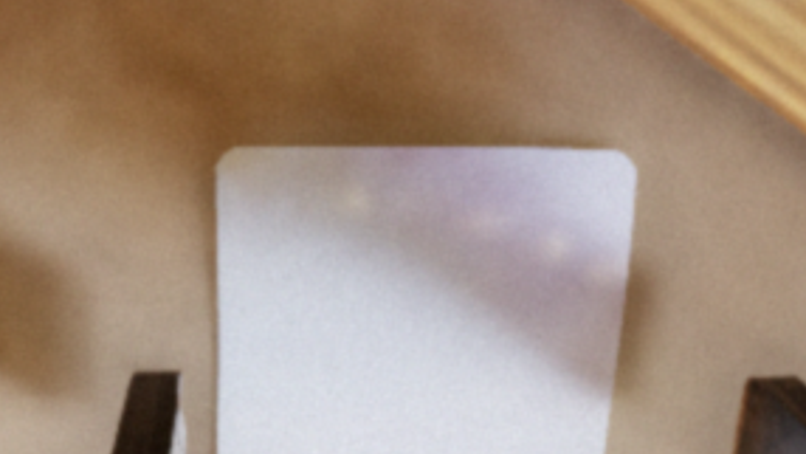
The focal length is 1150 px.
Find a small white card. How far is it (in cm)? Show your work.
Position in the image: (446, 446)
Opposite edges: (219, 400), (611, 400)
Size in pixels = 611 - 219 = 392 px
True size ~ 6.0 cm
Distance from the camera = focal length * true size / size in pixels = 1150 * 6.0 / 392 = 17.6 cm
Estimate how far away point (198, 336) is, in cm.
17.3
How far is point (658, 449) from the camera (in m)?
0.181
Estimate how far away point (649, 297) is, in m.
0.172
